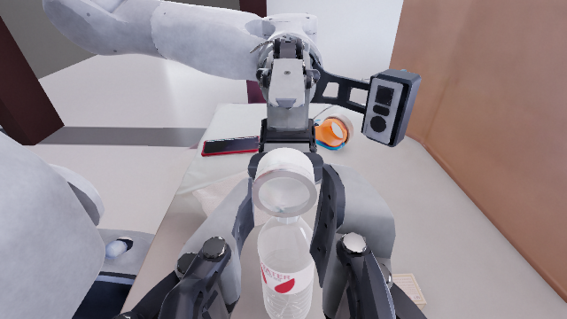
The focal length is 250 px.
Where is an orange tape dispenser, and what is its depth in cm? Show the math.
Location: (346, 127)
Opposite edges: (333, 113), (333, 150)
Span in the image = 150 - 113 = 37 px
Physical span ≈ 10.5 cm
Depth = focal length × physical span / span in the image = 250 × 10.5 / 37 = 70.9 cm
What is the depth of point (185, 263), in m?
0.08
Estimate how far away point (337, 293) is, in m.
0.09
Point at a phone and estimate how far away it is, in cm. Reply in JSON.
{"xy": [231, 148], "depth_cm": 72.0}
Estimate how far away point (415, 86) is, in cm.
21.7
